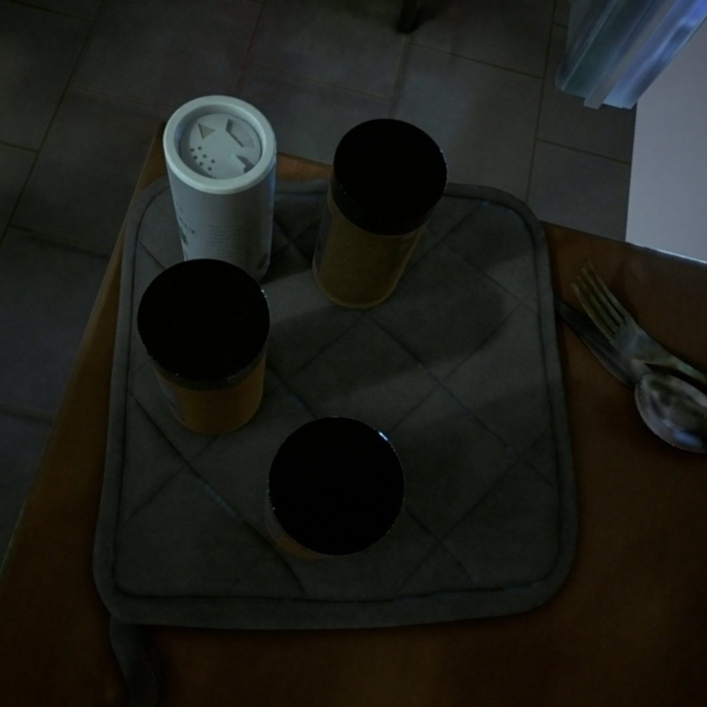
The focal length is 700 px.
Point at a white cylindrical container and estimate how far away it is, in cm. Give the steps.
Location: (226, 213)
Opposite edges: (170, 184), (274, 190)
Span in the image = √((274 − 170)² + (190 − 184)²) = 104 px
True span ≈ 3.9 cm
Distance = focal length × true span / span in the image = 700 × 3.9 / 104 = 26.2 cm
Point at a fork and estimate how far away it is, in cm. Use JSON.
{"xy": [648, 352], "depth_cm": 36.0}
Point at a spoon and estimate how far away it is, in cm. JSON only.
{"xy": [681, 400], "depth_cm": 35.3}
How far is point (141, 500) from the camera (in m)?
0.300
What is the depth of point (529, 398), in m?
0.341
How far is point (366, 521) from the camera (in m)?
0.222
